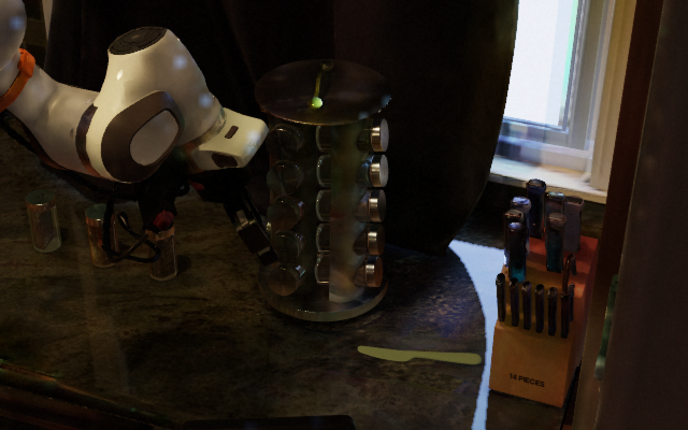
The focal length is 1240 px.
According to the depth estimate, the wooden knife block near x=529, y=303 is 1.57 m from the camera.
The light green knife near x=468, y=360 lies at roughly 1.73 m from the camera.
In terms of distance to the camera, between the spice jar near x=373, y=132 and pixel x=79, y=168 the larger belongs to the spice jar near x=373, y=132.
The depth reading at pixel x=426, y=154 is 1.96 m.
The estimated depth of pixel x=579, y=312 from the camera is 1.60 m.
